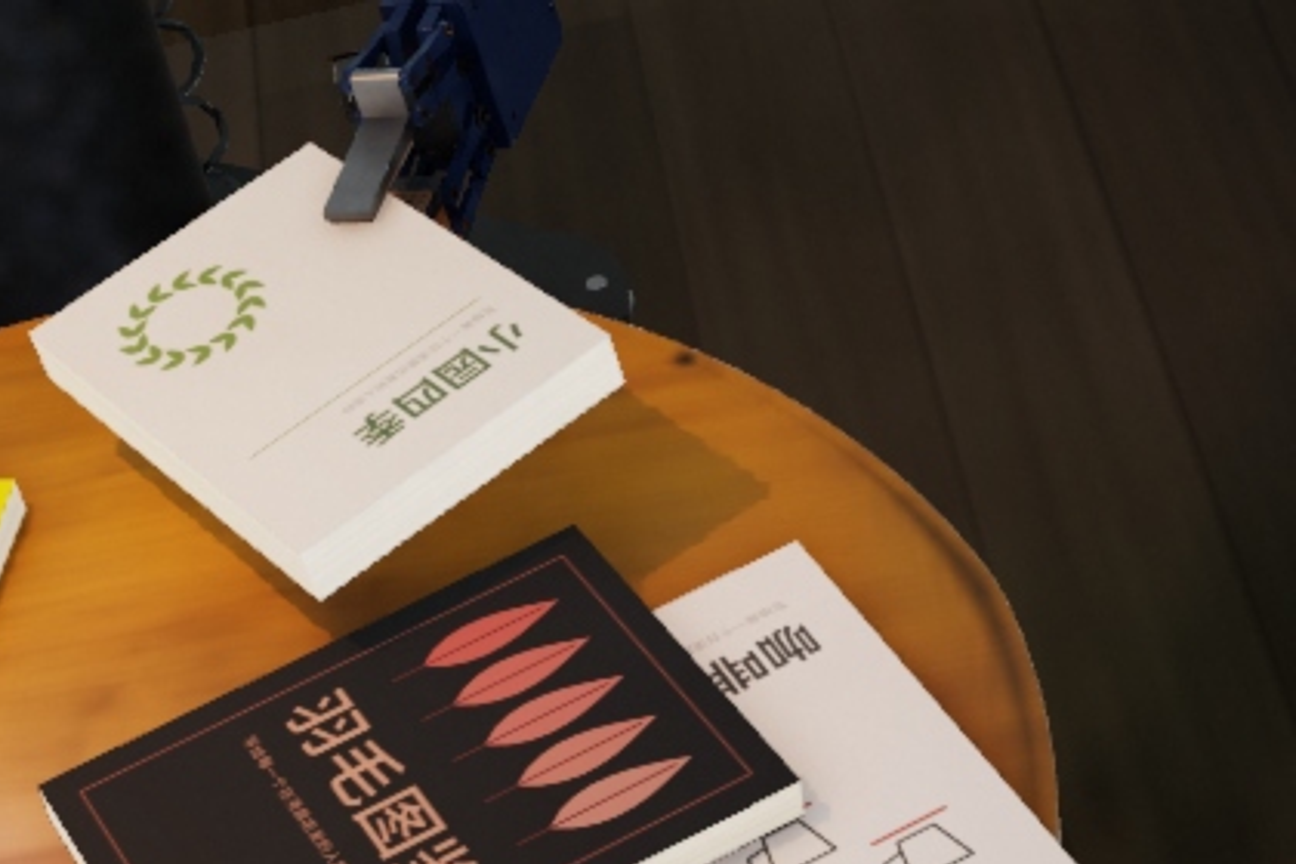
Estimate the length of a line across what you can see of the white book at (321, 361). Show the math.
True size ≈ 15.5 cm
Opposite edges: (167, 472), (477, 250)
Apparent size = √((477 - 167)² + (472 - 250)²) = 381 px
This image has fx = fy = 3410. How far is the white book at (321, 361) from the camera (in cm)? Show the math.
Depth = focal length × true size / apparent size = 3410 × 15.5 / 381 = 138.7 cm
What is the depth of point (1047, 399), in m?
2.428
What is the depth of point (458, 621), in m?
1.308
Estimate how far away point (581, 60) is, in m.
2.827
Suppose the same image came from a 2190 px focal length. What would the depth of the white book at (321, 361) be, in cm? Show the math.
Depth = focal length × true size / apparent size = 2190 × 15.5 / 381 = 89.1 cm
